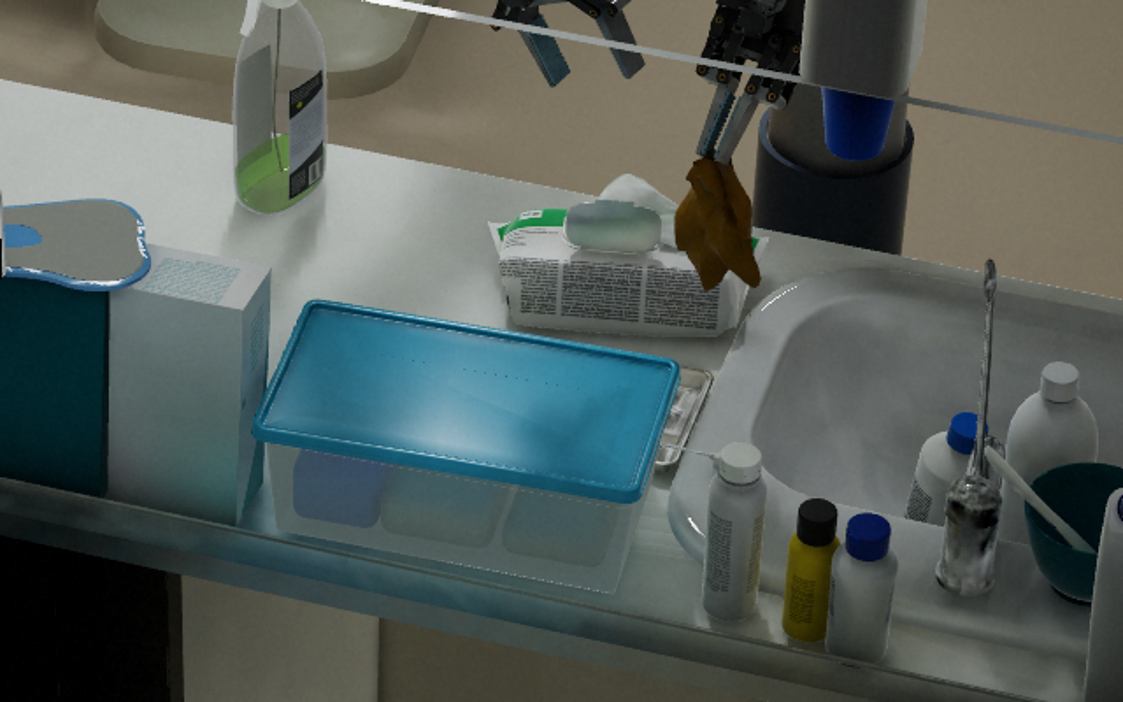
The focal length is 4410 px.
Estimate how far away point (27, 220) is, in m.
3.783
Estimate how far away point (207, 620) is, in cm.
396.4
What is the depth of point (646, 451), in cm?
374.2
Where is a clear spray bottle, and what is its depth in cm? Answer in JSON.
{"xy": [269, 185], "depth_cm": 417.3}
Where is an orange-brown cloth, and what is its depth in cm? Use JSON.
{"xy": [729, 230], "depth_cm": 381.3}
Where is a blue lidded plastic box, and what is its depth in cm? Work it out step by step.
Location: (411, 501)
Endpoints: (275, 514), (638, 523)
Size in the image = √((638 - 275)² + (523 - 514)²) = 363 px
True size ≈ 32.6 cm
Depth = focal length × true size / size in the image = 4410 × 32.6 / 363 = 396.0 cm
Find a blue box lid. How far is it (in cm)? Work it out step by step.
Location: (367, 408)
Endpoints: (275, 367), (662, 433)
Size in the image = √((662 - 275)² + (433 - 367)²) = 393 px
True size ≈ 34.3 cm
Depth = focal length × true size / size in the image = 4410 × 34.3 / 393 = 384.9 cm
